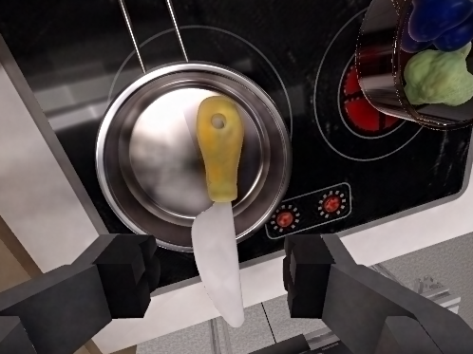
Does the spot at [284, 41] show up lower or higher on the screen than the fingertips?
Higher.
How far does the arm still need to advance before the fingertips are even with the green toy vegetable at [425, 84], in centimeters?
Approx. 8.9cm.
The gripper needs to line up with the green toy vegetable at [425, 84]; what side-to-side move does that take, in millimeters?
107mm right.
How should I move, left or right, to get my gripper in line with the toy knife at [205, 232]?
Left.
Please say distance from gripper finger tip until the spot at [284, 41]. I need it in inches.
Approx. 4.9in.
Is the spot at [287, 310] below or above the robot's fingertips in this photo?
Below.
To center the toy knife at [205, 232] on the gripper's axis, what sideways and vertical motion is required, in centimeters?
1.4cm left, 2.7cm down.
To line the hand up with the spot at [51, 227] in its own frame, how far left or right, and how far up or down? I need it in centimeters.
11.1cm left, 3.0cm down.
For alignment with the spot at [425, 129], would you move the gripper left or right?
Right.
